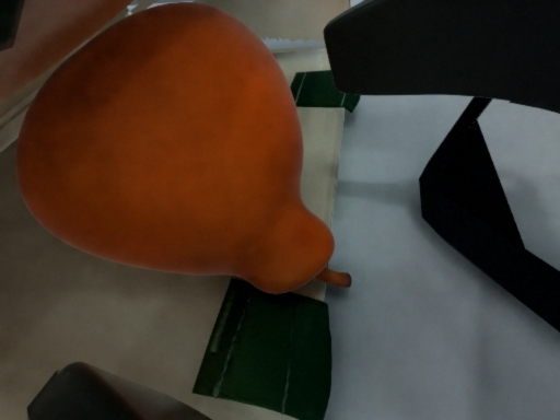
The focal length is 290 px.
distance from the spot at <70, 172> to the orange fruit at pixel <205, 161> is roughly twenty-seven millimetres
Comparing how far the spot at <442, 210> and the orange fruit at pixel <205, 161> are from the camera, the farther is the spot at <442, 210>.
The straight-line distance between the spot at <242, 293> and the spot at <223, 206> is forty-seven millimetres.
distance from the spot at <51, 84> to the spot at <127, 253> is roughly forty millimetres
The spot at <70, 172> appears at a camera distance of fifty-nine millimetres.
From the lens, the spot at <127, 253> is about seventy-three millimetres away.
A straight line from the spot at <458, 24> to the spot at <442, 210> would be sixty-three millimetres long.
The spot at <51, 84> is at a depth of fifty-eight millimetres.
